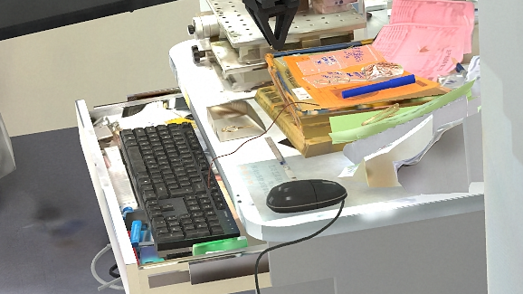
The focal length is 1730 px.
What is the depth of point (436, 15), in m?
2.750
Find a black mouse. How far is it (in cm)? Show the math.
Location: (302, 193)
Edge pixels: (266, 200), (346, 190)
Apparent span = sqrt((346 - 266)^2 + (200 - 190)^2) = 81 px
Actual span: about 11.2 cm
Distance from the camera = focal length * actual span / apparent span = 1730 * 11.2 / 81 = 239.2 cm
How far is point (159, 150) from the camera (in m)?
2.731
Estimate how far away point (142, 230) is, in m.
2.531
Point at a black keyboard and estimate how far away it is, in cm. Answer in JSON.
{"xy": [168, 182], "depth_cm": 261.3}
